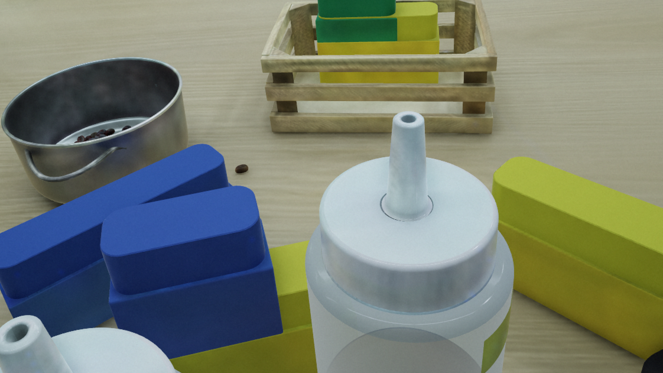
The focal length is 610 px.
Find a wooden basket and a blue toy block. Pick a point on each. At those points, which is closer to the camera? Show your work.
Wooden basket: pixel (312, 101), depth ≈ 48.1 cm
Blue toy block: pixel (179, 285), depth ≈ 23.0 cm
Depths: 23.0 < 48.1
Closer to the camera: blue toy block
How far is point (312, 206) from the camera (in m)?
0.379
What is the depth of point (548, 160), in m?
0.394
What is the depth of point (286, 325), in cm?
25.3
